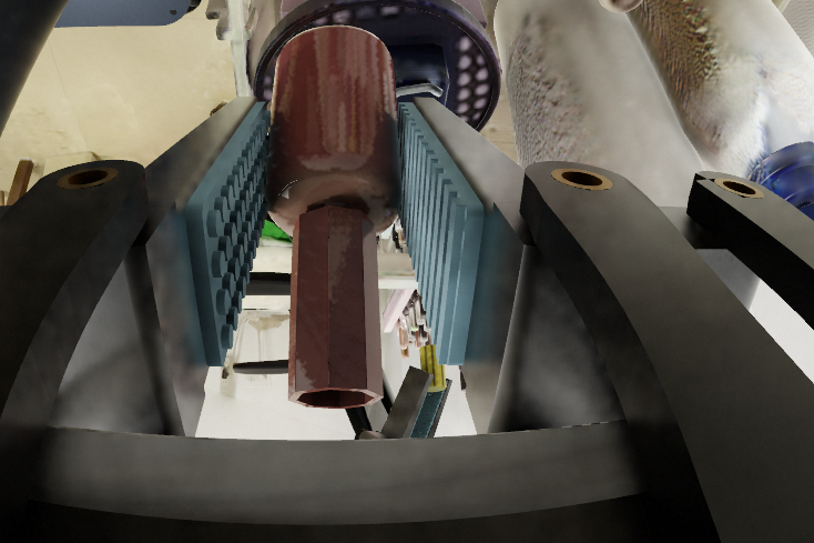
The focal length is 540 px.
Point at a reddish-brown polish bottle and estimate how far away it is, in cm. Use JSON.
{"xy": [331, 108], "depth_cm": 10.3}
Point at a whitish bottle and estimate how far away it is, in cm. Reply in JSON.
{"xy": [709, 27], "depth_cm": 14.8}
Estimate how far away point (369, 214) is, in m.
0.107
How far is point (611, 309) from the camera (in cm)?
2.9
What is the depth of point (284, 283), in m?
1.102
